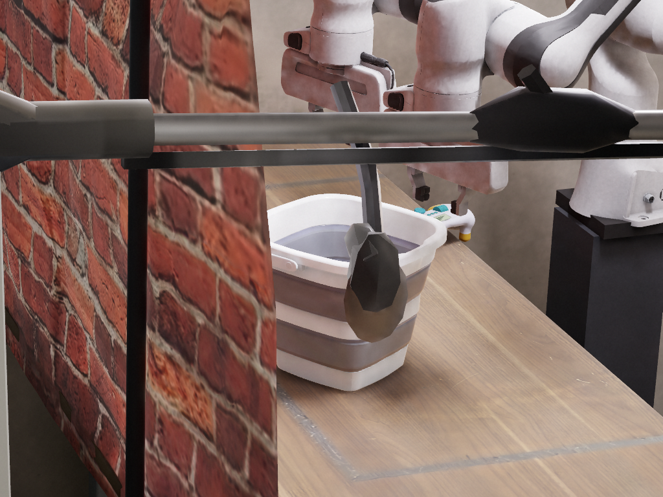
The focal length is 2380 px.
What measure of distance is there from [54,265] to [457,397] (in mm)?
565

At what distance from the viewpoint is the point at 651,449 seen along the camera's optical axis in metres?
3.073

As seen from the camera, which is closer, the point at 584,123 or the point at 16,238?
the point at 584,123

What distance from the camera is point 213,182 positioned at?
2473 millimetres

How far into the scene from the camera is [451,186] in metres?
4.339

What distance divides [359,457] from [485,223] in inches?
56.31

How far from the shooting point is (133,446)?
106.43 inches

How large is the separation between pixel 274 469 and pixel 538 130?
1.177 meters

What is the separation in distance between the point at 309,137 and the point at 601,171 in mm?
2546

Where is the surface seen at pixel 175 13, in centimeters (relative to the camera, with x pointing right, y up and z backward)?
(-16.5, 24.9, -252.5)

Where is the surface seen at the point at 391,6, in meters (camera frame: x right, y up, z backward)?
(0.083, 0.335, -3.300)

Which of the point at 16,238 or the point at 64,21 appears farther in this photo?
the point at 16,238

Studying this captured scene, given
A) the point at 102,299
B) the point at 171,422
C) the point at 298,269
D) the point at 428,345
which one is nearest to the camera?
the point at 171,422

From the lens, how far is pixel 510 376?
3269 millimetres

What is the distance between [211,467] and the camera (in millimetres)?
2601

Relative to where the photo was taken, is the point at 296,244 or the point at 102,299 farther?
the point at 296,244

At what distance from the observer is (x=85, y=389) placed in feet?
10.049

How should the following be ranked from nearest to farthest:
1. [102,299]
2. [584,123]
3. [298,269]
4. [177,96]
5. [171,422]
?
1. [584,123]
2. [177,96]
3. [171,422]
4. [102,299]
5. [298,269]

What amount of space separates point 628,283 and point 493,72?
876 millimetres

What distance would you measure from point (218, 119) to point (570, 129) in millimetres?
200

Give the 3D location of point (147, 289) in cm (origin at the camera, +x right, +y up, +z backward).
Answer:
(-20.9, -4.7, -270.1)

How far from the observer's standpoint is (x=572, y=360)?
131.14 inches

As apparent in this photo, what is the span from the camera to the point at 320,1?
3267 millimetres
